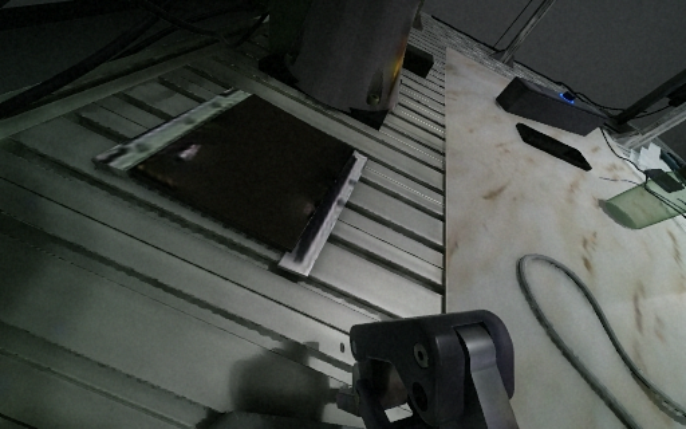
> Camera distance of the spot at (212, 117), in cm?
22.3 cm
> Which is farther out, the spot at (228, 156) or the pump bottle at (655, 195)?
the pump bottle at (655, 195)
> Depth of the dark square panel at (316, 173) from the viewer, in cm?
22.2 cm
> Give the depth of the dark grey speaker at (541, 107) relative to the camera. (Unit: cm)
53.3 cm
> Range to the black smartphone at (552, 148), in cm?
46.8 cm
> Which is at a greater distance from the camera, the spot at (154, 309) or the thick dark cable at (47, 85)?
the thick dark cable at (47, 85)
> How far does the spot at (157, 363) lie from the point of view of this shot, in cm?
12.3 cm
